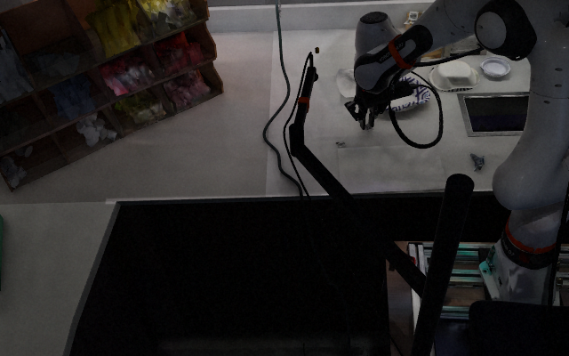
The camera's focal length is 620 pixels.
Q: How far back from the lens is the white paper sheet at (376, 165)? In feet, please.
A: Looks like 5.6 feet.
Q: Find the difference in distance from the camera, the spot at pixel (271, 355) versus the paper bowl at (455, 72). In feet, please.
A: That's about 1.2 feet.
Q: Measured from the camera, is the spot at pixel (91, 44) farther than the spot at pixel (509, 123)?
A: no
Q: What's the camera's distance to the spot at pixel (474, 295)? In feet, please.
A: About 5.0 feet.
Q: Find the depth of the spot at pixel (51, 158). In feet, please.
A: I'd say 5.8 feet.
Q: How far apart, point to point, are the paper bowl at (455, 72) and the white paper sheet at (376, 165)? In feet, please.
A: Roughly 1.4 feet.
